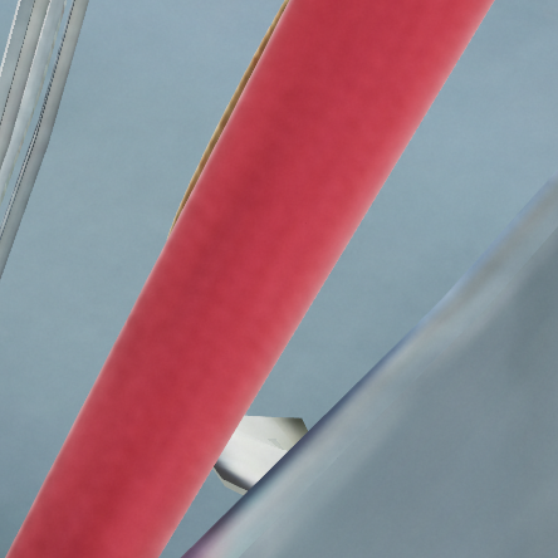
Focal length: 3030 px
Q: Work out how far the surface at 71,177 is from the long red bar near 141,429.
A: 1.52 m
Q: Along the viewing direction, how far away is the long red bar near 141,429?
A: 0.39 m
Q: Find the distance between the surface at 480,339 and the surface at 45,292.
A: 1.36 m
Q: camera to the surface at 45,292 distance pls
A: 1.83 m
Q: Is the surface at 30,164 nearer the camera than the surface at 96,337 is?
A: yep
